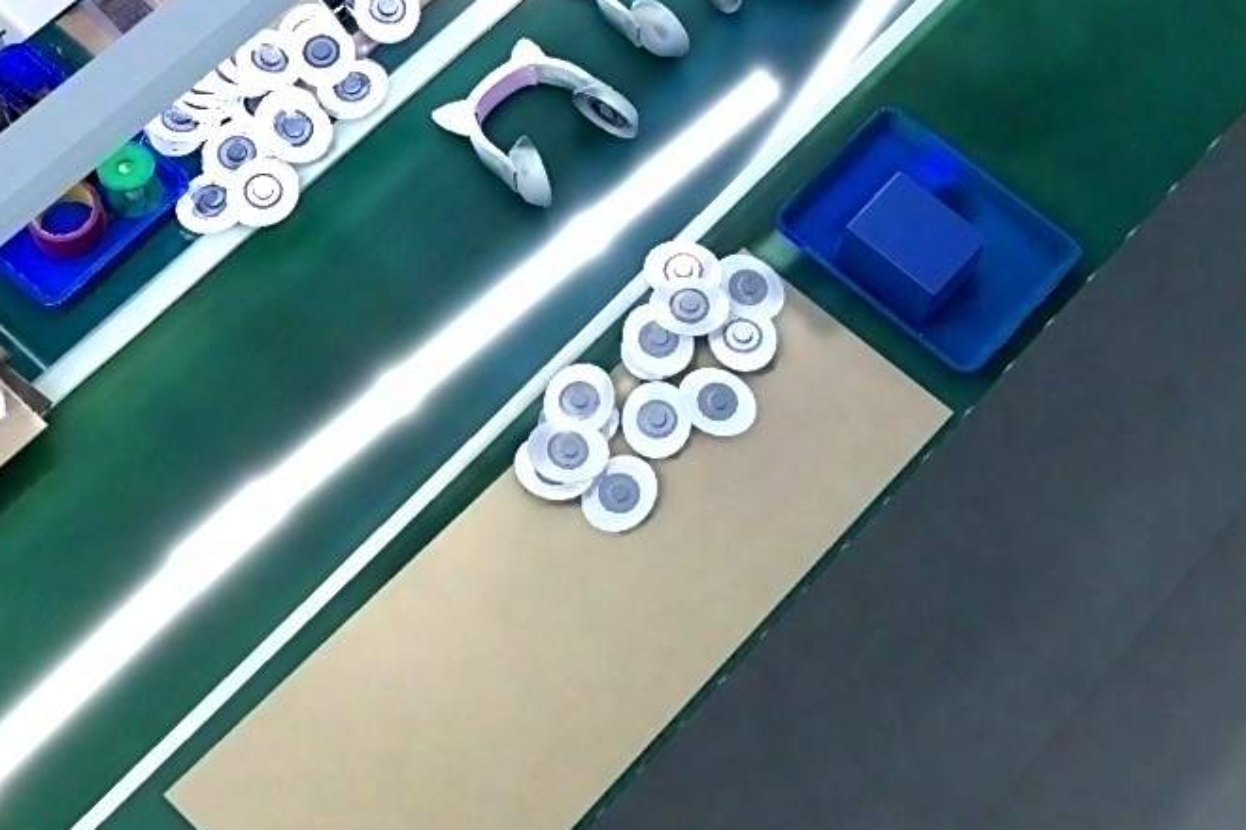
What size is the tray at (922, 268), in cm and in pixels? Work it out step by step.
Real span ≈ 32.0 cm
Opposite edges: (830, 160), (1028, 316)
Span in pixels = sqrt((1028 - 830)^2 + (316 - 160)^2) = 252 px
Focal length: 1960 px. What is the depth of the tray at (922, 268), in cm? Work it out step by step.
Distance from the camera = focal length * real span / span in pixels = 1960 * 32.0 / 252 = 248.9 cm
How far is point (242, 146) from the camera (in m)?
2.493
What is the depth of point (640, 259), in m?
2.469
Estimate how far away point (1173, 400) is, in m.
3.184
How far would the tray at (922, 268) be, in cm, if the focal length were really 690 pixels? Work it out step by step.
Distance from the camera = focal length * real span / span in pixels = 690 * 32.0 / 252 = 87.6 cm
